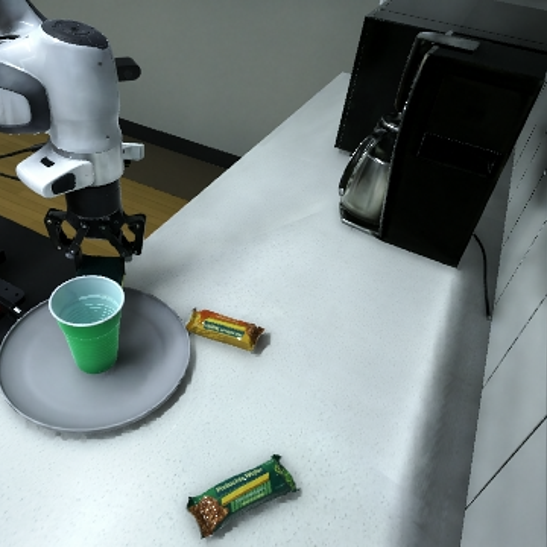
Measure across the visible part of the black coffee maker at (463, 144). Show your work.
True size ≈ 22.2 cm
Endpoints: (398, 114), (505, 164)
Apparent size = √((505 - 398)² + (164 - 114)²) = 118 px
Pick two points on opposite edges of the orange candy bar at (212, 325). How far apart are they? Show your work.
True size ≈ 11.4 cm
Endpoints: (188, 318), (258, 339)
Apparent size = √((258 - 188)² + (339 - 318)²) = 73 px
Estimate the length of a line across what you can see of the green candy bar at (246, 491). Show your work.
True size ≈ 12.9 cm
Endpoints: (194, 519), (288, 470)
Apparent size = √((288 - 194)² + (519 - 470)²) = 106 px
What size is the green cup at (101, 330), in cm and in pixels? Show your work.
True size ≈ 12.8 cm
Endpoints: (75, 278), (116, 360)
Apparent size = √((116 - 75)² + (360 - 278)²) = 92 px
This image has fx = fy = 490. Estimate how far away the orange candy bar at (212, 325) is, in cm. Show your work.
Distance = focal length · true size / apparent size = 490 · 11.4 / 73 = 76.5 cm
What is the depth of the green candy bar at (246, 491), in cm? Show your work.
Distance = focal length · true size / apparent size = 490 · 12.9 / 106 = 59.6 cm
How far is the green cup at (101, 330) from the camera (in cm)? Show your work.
Distance = focal length · true size / apparent size = 490 · 12.8 / 92 = 68.2 cm
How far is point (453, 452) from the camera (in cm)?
64.8
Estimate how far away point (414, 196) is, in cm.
91.5
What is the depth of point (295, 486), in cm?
58.5
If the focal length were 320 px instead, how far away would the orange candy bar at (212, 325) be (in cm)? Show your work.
Distance = focal length · true size / apparent size = 320 · 11.4 / 73 = 50.0 cm
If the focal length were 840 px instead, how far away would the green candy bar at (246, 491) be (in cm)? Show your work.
Distance = focal length · true size / apparent size = 840 · 12.9 / 106 = 102.2 cm
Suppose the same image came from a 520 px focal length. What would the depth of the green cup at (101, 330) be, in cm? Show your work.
Distance = focal length · true size / apparent size = 520 · 12.8 / 92 = 72.3 cm
